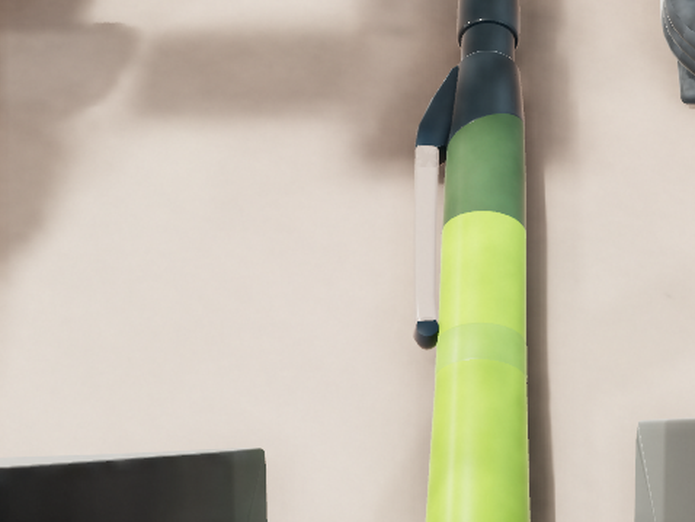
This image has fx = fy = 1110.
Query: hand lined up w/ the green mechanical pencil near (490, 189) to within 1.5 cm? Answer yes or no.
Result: no
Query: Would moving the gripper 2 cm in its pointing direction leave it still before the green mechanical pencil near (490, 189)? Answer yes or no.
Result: yes
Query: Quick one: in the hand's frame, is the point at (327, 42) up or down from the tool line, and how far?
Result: Move the gripper 4.6 cm up.
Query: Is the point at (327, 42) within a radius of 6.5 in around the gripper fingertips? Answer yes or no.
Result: yes
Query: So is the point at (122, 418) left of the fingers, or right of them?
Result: Easy: left.
